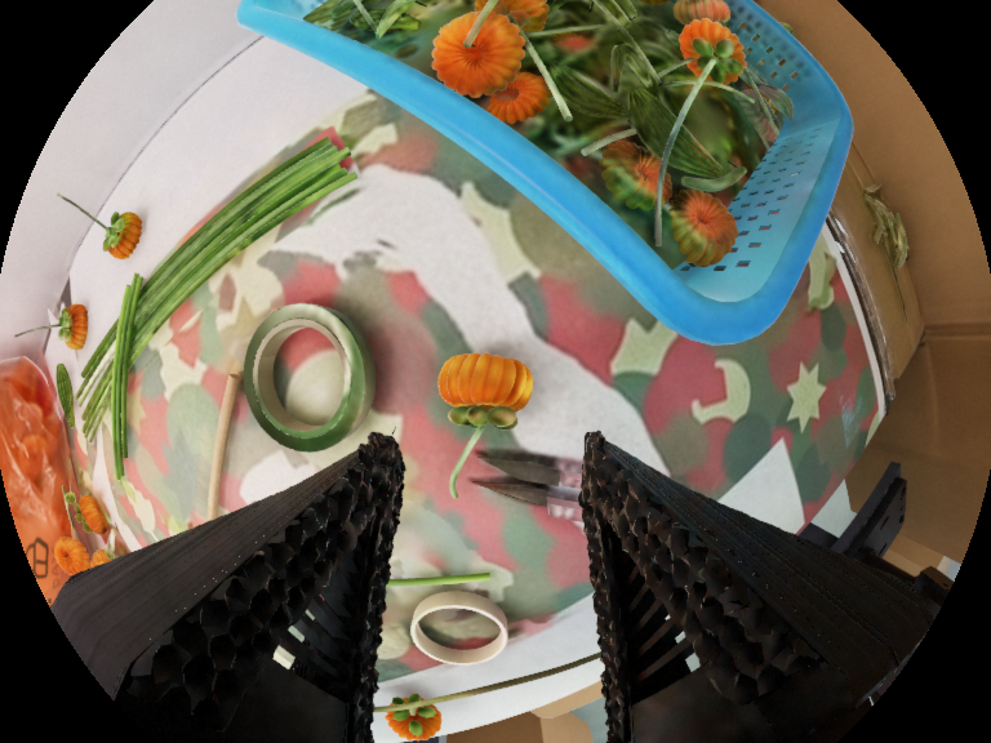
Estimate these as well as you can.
Operator: Okay so which is closer to the fingers, the green tape roll seen at (266,342) or the blue plastic basket seen at (536,174)?
Robot: the blue plastic basket
Operator: How far is the green stem seen at (325,161) from where the fingertips are? Report lengths in millimetres.
Robot: 150 mm
Operator: Measured only along the gripper's pointing direction, how far away from the fingertips is the surface at (787,182)? Report lengths in millimetres.
Robot: 55 mm
Operator: What planar nudge makes the fingers point straight at the surface at (796,270)? Report lengths in millimetres.
Robot: 97 mm right / 51 mm up
Operator: Check the wrist cam and decide if the hand goes up or down to aim at the surface at (787,182).
Robot: up
Operator: Fingertips to the surface at (532,81), what's the distance? Report lengths in millimetres.
Robot: 132 mm
Operator: Project the fingertip-to-surface at (796,270) vector onto the approach axis: how long is it? Report lengths in millimetres.
Robot: 18 mm
Operator: Sideways distance, fingertips to the surface at (787,182)? Report lengths in millimetres.
Robot: 125 mm right
